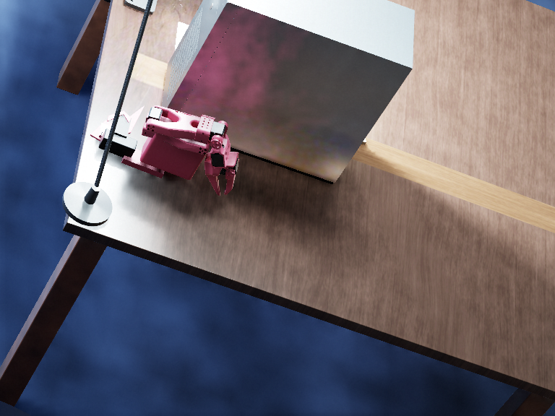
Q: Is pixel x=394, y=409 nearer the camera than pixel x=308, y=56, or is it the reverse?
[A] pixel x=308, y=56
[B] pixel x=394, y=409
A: [A] pixel x=308, y=56
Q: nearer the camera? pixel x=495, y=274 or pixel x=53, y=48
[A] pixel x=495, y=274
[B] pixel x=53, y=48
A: [A] pixel x=495, y=274
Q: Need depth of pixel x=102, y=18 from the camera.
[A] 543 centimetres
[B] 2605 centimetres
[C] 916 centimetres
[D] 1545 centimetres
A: [A] 543 centimetres
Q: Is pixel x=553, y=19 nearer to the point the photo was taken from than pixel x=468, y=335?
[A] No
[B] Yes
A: [A] No
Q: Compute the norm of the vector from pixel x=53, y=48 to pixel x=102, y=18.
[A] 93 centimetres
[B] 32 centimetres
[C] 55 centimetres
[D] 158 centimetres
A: [B] 32 centimetres
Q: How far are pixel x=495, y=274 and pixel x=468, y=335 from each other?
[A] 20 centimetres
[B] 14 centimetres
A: [A] 20 centimetres
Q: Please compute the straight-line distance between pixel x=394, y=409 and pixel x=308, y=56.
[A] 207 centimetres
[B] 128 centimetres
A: [B] 128 centimetres
